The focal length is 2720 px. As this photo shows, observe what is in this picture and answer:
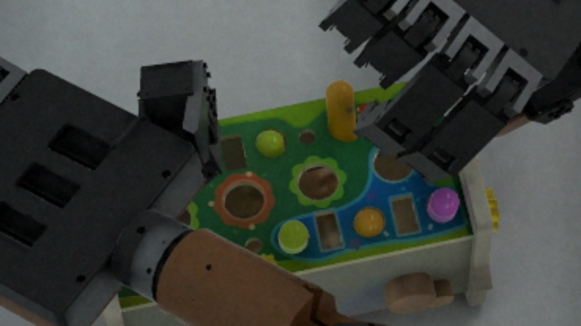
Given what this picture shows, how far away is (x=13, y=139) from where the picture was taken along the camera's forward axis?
1.525 metres

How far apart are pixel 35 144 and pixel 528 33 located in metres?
0.285

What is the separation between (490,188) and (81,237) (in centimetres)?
33.8

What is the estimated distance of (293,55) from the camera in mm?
1842

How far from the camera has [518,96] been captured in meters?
1.528

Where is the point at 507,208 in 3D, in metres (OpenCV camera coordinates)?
(0.144, 0.030, 1.794)

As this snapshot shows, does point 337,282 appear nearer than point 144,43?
Yes

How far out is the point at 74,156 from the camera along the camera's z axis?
1535 millimetres

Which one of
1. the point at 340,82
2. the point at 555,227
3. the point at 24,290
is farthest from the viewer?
the point at 555,227

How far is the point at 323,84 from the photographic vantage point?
72.17 inches

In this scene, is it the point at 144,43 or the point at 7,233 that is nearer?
the point at 7,233

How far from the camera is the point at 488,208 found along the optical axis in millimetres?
1647

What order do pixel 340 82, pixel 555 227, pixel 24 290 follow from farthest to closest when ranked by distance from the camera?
pixel 555 227
pixel 340 82
pixel 24 290

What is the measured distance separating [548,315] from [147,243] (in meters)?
0.393

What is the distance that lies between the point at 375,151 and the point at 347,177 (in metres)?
0.024

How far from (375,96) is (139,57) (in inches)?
8.37

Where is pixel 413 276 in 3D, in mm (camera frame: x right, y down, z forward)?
(77, 71, 1703)

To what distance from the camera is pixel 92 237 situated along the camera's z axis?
4.846ft

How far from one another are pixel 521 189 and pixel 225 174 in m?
0.225

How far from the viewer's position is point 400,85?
1.706 m

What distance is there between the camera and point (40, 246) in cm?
148.0

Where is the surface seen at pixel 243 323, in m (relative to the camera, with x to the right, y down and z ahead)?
(-0.025, 0.084, 1.426)
